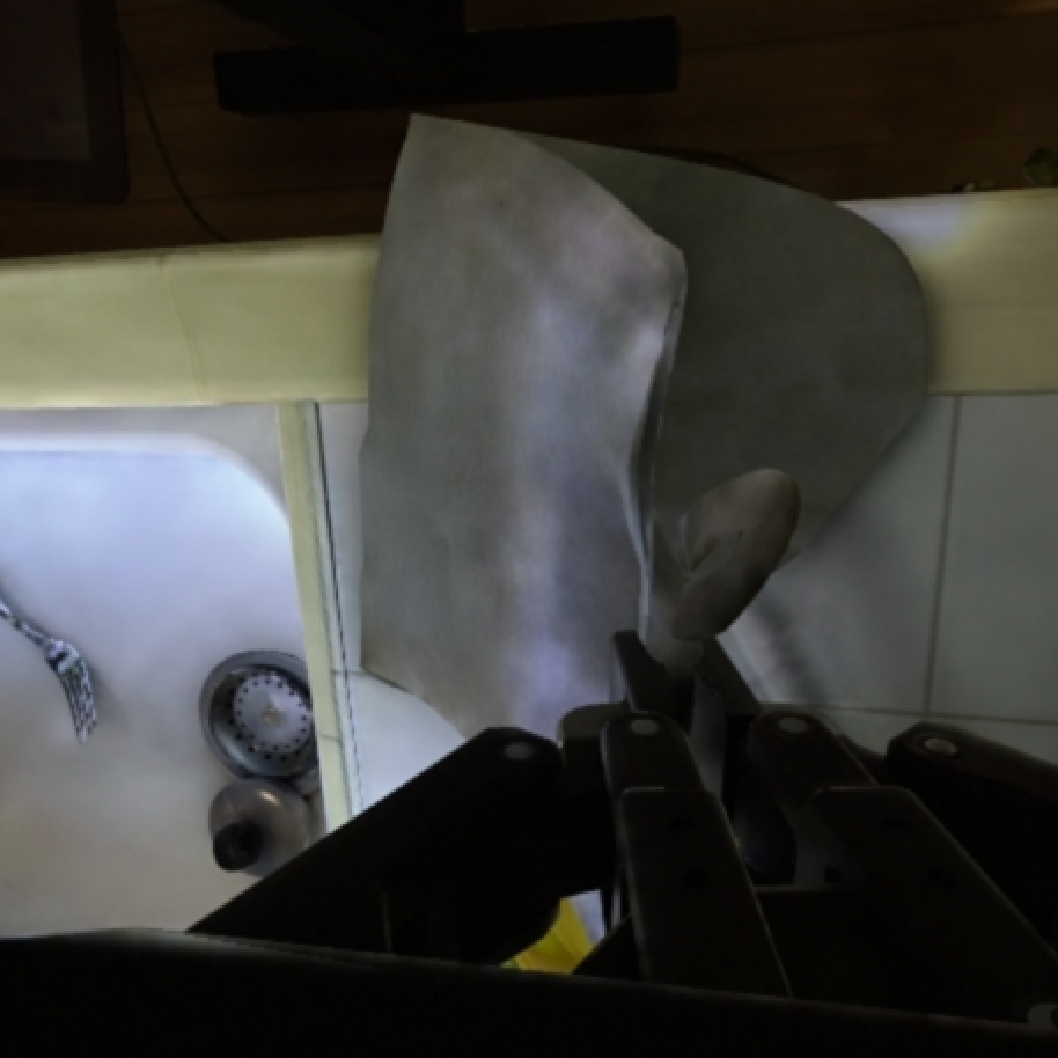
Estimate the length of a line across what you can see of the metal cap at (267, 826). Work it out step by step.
Real span ≈ 7.3 cm
Opposite edges: (208, 826), (311, 826)
Apparent span = 311 − 208 = 103 px
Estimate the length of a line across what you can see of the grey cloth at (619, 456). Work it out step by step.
Real span ≈ 15.5 cm
Opposite edges: (368, 414), (846, 495)
Apparent span = √((846 − 368)² + (495 − 414)²) = 485 px
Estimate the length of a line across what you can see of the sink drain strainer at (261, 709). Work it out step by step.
Real span ≈ 7.7 cm
Opposite edges: (261, 669), (261, 775)
Apparent span = 775 − 669 = 106 px
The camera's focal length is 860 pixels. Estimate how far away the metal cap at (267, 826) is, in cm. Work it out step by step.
Distance = focal length × real span ÷ apparent span = 860 × 7.3 ÷ 103 = 61.0 cm
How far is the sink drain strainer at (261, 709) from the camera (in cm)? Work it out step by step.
Distance = focal length × real span ÷ apparent span = 860 × 7.7 ÷ 106 = 62.5 cm
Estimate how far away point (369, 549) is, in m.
0.31
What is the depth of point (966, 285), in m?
0.25
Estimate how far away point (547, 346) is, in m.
0.17
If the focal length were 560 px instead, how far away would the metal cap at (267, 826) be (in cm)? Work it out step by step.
Distance = focal length × real span ÷ apparent span = 560 × 7.3 ÷ 103 = 39.7 cm
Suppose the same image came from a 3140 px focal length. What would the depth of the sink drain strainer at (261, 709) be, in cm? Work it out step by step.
Distance = focal length × real span ÷ apparent span = 3140 × 7.7 ÷ 106 = 228.1 cm
